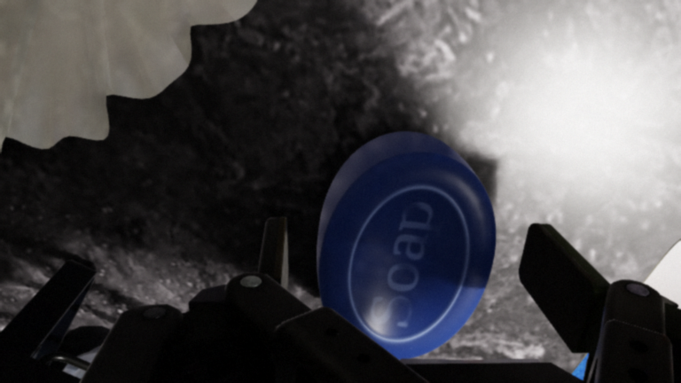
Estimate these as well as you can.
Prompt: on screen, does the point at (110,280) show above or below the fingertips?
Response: below

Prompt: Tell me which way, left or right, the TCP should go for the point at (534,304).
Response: right

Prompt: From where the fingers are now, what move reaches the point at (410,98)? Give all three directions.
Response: right by 0.2cm, up by 4.5cm, forward by 1.1cm

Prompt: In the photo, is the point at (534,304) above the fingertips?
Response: no

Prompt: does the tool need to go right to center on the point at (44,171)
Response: no

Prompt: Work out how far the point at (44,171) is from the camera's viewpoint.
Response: approx. 17.1cm

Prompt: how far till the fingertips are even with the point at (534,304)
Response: approx. 1.1cm

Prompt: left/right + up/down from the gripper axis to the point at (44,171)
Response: left by 12.0cm, up by 2.2cm

